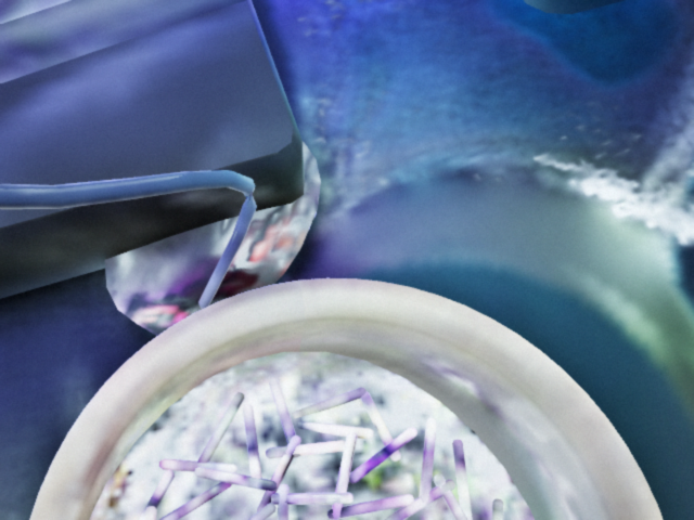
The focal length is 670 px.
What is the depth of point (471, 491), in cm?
10.5
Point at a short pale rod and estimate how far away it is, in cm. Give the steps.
Pixel: (319, 496)
Endpoints: (286, 498), (353, 498)
Apparent size = 353 − 286 = 67 px
Physical size ≈ 1.0 cm
Depth = focal length × physical size / apparent size = 670 × 1.0 / 67 = 10.0 cm
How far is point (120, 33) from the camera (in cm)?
6.8
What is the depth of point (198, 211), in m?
0.122
